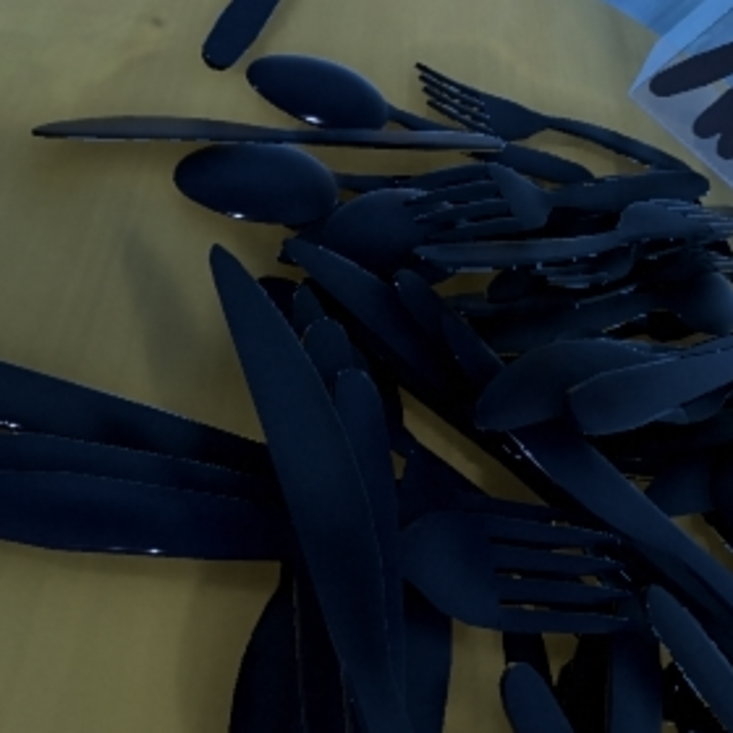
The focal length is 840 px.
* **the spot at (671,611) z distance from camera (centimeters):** 20.6
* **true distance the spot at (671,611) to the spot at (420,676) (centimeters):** 6.0
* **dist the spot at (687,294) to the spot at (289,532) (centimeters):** 17.5
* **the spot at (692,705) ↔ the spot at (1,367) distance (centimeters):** 16.6
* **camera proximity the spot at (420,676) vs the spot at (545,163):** spot at (420,676)
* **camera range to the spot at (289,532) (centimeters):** 16.7
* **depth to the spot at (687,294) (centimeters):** 28.8
